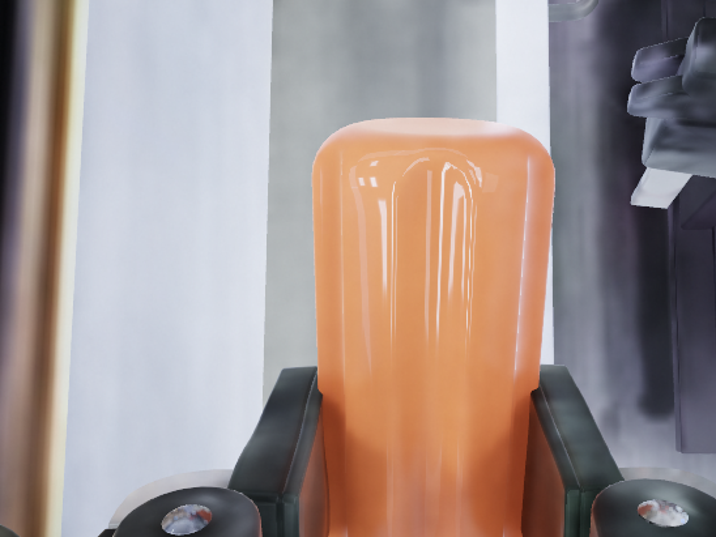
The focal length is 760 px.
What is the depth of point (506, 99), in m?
0.266
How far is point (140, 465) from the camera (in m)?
0.181
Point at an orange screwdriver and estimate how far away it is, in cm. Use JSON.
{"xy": [423, 277], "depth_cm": 8.3}
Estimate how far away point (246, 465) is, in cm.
7.9
